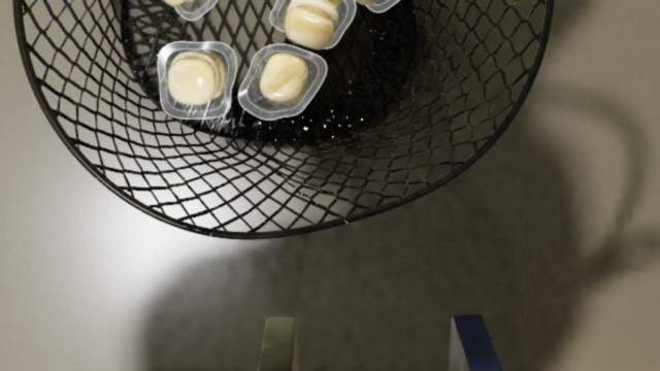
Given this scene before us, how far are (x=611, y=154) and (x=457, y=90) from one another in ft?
0.333

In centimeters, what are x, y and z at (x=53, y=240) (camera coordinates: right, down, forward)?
(-14.7, 2.9, 34.2)

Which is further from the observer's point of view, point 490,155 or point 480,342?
point 490,155

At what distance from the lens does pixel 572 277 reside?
0.385 meters

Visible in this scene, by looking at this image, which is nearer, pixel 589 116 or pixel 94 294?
pixel 94 294

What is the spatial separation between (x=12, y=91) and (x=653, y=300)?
386 mm

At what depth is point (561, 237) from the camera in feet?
1.249

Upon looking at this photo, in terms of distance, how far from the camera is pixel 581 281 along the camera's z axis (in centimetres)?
38.6

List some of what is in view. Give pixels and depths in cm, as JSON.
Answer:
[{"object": "black wire mesh basket", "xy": [47, 111], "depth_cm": 22.7}]

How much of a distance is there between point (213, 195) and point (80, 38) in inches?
4.15

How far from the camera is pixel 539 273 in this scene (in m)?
0.382

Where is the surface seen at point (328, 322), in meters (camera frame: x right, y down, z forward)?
(-0.001, 0.078, 0.369)

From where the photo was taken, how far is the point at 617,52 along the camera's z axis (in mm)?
369

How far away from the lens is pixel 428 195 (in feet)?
1.201

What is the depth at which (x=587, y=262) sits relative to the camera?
38.5 cm

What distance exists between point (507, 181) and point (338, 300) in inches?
4.69

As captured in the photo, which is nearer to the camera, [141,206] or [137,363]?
[141,206]

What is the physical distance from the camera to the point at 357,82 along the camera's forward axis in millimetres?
352
